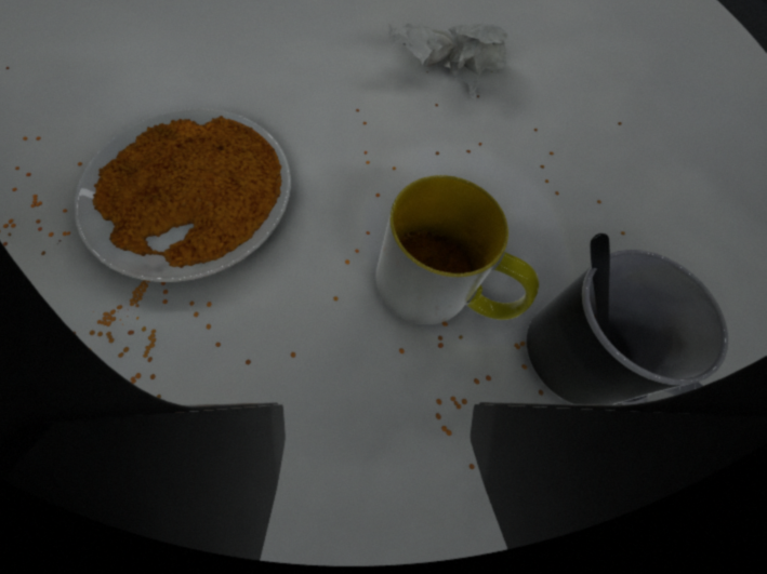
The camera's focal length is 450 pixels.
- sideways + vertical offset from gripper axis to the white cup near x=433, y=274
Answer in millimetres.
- 46 millimetres to the right, 47 millimetres down.
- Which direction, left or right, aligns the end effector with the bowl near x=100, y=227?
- Left.
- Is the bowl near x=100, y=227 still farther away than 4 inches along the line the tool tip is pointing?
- Yes.
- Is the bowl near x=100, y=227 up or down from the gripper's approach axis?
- Down.
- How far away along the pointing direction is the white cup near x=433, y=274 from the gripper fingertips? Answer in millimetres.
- 173 millimetres.
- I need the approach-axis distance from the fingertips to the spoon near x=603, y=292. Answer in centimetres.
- 17.9 centimetres.
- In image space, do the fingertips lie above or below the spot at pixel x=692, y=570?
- Above.
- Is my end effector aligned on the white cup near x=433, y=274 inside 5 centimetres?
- No.
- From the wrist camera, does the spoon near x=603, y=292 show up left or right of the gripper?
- Right.
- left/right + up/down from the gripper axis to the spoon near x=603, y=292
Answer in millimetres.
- 164 millimetres to the right, 65 millimetres down.
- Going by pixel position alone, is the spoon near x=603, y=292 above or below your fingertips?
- Above.
